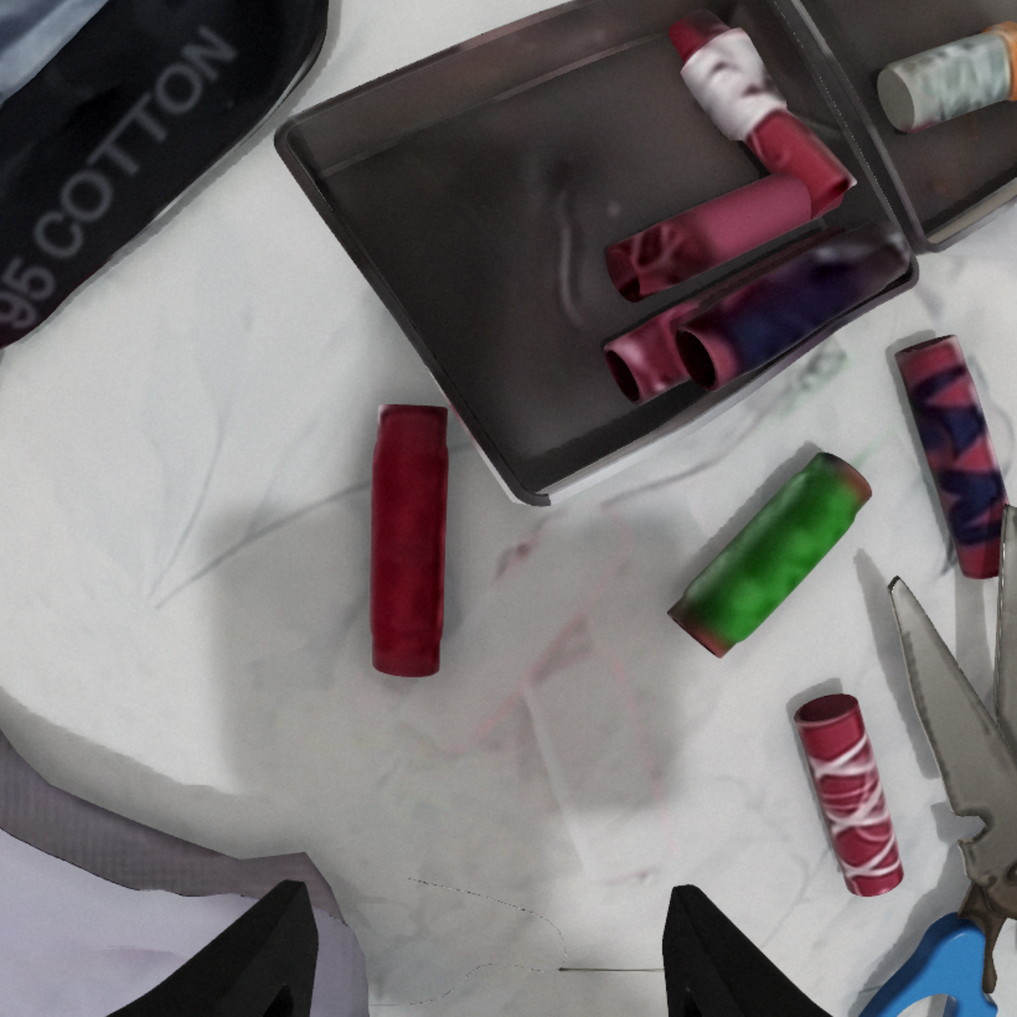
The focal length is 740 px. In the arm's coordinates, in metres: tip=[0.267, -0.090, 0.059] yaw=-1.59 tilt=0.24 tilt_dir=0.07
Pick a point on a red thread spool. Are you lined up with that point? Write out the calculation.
Red thread spool: at (404, 579)
Where the gripper would land: (505, 724)
Offset right in the image: about -0.021 m
Offset up in the image: about 0.038 m
Image right, in the arm's axes = (cos(yaw), sin(yaw)) = (cos(-1.59), sin(-1.59)) = (-0.019, -1.000)
Image up, in the arm's axes = (-sin(yaw), cos(yaw)) = (1.000, -0.019)
Move = offset right * image right + offset up * image up = -0.021 * (-0.019, -1.000) + 0.038 * (1.000, -0.019) = (0.038, 0.020) m
New position = tip + move = (0.267, -0.090) + (0.038, 0.020) = (0.305, -0.070) m
Distance to move = sqrt(0.038^2 + 0.020^2) = 0.043 m
Lined up (within 0.02 m)? 0.043 >= 0.02, so no
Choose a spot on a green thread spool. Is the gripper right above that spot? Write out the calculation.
Green thread spool: at (752, 569)
Where the gripper would land: (505, 724)
Offset right in the image: about 0.051 m
Offset up in the image: about 0.040 m
Image right, in the arm's axes = (cos(yaw), sin(yaw)) = (cos(-1.59), sin(-1.59)) = (-0.019, -1.000)
Image up, in the arm's axes = (-sin(yaw), cos(yaw)) = (1.000, -0.019)
Move = offset right * image right + offset up * image up = 0.051 * (-0.019, -1.000) + 0.040 * (1.000, -0.019) = (0.039, -0.052) m
New position = tip + move = (0.267, -0.090) + (0.039, -0.052) = (0.306, -0.142) m
Distance to move = sqrt(0.039^2 + (-0.052)^2) = 0.065 m
Lined up (within 0.02 m)? 0.065 >= 0.02, so no
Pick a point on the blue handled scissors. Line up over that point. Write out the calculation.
Blue handled scissors: at (992, 769)
Where the gripper would land: (505, 724)
Offset right in the image: about 0.117 m
Offset up in the image: about -0.014 m
Image right, in the arm's axes = (cos(yaw), sin(yaw)) = (cos(-1.59), sin(-1.59)) = (-0.019, -1.000)
Image up, in the arm's axes = (-sin(yaw), cos(yaw)) = (1.000, -0.019)
Move = offset right * image right + offset up * image up = 0.117 * (-0.019, -1.000) + (-0.014) * (1.000, -0.019) = (-0.016, -0.117) m
New position = tip + move = (0.267, -0.090) + (-0.016, -0.117) = (0.251, -0.207) m
Distance to move = sqrt((-0.016)^2 + (-0.117)^2) = 0.118 m
Already lined up (within 0.02 m)? 0.118 >= 0.02, so no
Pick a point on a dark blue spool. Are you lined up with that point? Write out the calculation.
Dark blue spool: at (723, 351)
Where the gripper would land: (505, 724)
Offset right in the image: about 0.036 m
Offset up in the image: about 0.081 m
Image right, in the arm's axes = (cos(yaw), sin(yaw)) = (cos(-1.59), sin(-1.59)) = (-0.019, -1.000)
Image up, in the arm's axes = (-sin(yaw), cos(yaw)) = (1.000, -0.019)
Move = offset right * image right + offset up * image up = 0.036 * (-0.019, -1.000) + 0.081 * (1.000, -0.019) = (0.080, -0.038) m
New position = tip + move = (0.267, -0.090) + (0.080, -0.038) = (0.347, -0.128) m
Distance to move = sqrt(0.080^2 + (-0.038)^2) = 0.089 m
Lined up (within 0.02 m)? 0.089 >= 0.02, so no
